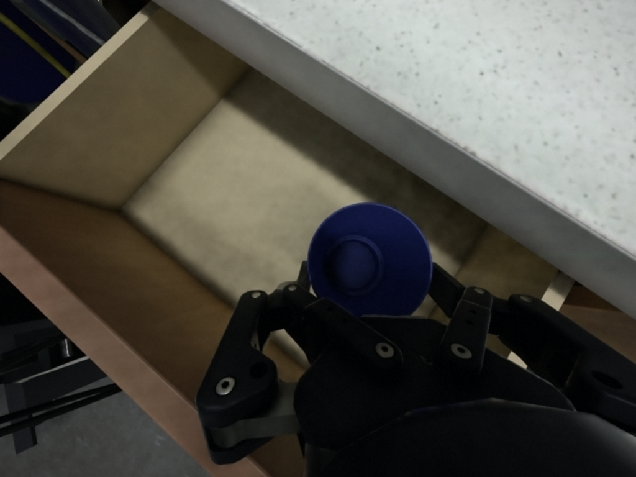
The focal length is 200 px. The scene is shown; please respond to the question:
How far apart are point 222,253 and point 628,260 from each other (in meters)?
0.285

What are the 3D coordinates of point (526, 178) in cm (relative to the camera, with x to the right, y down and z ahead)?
(8.5, -2.4, 8.2)

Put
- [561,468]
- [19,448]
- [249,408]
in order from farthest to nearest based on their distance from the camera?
[19,448]
[249,408]
[561,468]

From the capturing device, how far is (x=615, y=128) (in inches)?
3.35

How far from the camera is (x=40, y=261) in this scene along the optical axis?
11.8 cm

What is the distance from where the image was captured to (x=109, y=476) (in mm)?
833

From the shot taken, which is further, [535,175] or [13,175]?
[13,175]

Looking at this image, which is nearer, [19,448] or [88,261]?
[88,261]

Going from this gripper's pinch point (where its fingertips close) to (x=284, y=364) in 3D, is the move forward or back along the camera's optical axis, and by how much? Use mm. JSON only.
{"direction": "forward", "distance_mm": 30}

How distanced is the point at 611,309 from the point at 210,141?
1.313 feet

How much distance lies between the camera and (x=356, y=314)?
0.452ft

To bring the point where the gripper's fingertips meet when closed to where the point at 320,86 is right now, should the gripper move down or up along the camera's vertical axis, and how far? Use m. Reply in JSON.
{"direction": "up", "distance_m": 0.101}

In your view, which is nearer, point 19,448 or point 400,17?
point 400,17

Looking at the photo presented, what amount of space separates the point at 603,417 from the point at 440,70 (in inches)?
5.32

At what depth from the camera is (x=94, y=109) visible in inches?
7.04

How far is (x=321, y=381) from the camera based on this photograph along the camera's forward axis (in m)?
0.064

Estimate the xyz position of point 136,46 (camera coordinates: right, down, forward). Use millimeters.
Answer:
(-158, -166, 176)

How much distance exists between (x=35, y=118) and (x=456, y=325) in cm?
31.3

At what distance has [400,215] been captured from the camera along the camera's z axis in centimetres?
13.2

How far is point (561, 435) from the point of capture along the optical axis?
30 mm

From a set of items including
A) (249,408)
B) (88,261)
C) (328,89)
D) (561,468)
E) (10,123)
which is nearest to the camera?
(561,468)

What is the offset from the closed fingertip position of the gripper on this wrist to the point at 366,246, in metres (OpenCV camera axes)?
(0.010, -0.014, 0.030)

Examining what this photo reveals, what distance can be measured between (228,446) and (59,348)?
0.633 feet

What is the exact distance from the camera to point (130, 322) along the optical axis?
12.2cm

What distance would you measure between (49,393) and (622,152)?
1.464 m

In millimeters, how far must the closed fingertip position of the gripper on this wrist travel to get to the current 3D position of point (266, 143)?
201

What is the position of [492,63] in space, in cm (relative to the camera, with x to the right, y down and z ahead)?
(7.8, -7.9, 9.1)
